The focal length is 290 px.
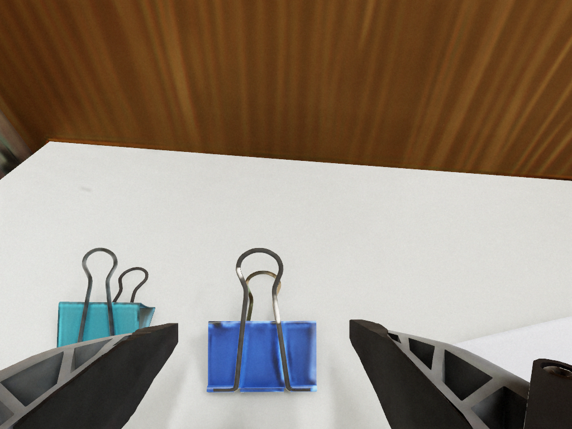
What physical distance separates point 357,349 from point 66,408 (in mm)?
88

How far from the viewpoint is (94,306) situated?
14.7 centimetres

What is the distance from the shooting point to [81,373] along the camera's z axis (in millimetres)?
65

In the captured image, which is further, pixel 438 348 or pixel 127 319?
pixel 127 319

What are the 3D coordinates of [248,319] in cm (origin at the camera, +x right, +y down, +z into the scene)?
(-2.1, 5.8, 16.0)

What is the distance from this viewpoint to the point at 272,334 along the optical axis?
0.448ft

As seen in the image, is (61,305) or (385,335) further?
(61,305)

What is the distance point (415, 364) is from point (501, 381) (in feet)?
0.056

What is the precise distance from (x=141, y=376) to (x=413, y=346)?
8.4 centimetres

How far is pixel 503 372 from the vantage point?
66 mm

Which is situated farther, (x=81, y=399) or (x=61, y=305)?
(x=61, y=305)

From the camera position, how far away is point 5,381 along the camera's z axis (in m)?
0.063

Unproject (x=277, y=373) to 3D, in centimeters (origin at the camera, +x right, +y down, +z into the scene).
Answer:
(-0.4, 7.6, 13.6)

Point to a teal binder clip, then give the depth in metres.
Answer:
(138, 316), 0.147 metres

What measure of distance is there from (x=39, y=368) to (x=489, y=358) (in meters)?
0.170

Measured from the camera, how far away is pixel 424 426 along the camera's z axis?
0.064m

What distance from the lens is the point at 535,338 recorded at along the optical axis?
0.140 metres

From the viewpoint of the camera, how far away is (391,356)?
0.264 feet

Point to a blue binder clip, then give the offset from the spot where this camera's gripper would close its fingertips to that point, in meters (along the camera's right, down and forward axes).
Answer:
[292, 342], offset (0.012, 0.010, 0.021)
